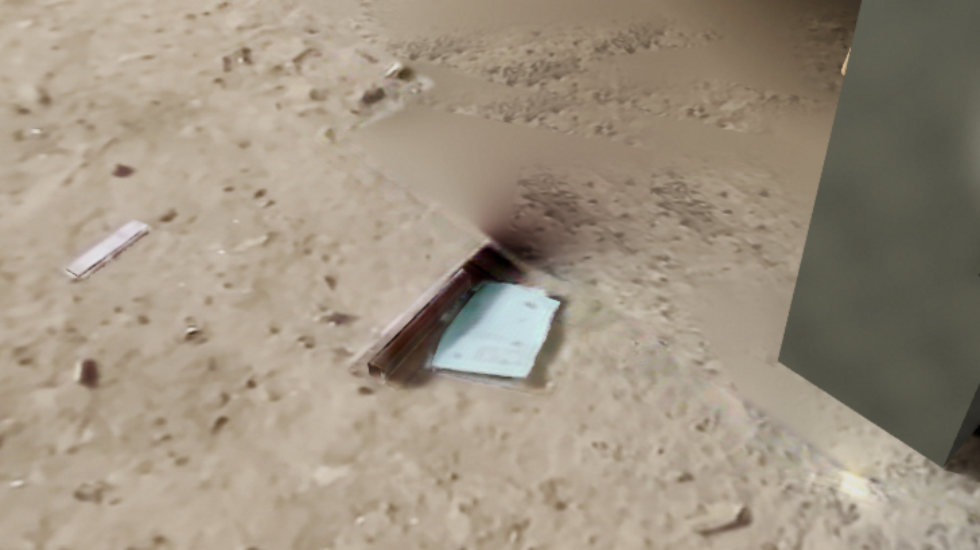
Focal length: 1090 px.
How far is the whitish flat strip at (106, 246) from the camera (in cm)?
64.6
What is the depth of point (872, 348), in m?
0.528
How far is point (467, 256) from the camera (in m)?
0.641
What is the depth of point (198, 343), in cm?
58.8
